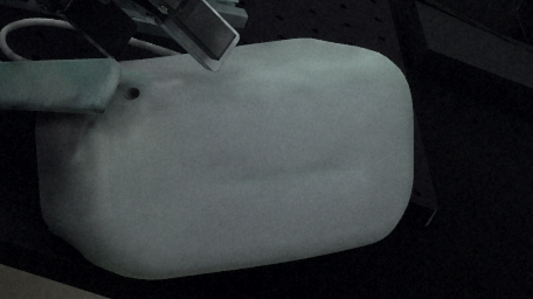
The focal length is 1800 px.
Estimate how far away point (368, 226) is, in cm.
88.1
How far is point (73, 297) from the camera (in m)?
2.119
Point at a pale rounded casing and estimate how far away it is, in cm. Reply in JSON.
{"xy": [235, 143], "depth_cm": 82.5}
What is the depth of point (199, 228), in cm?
82.2
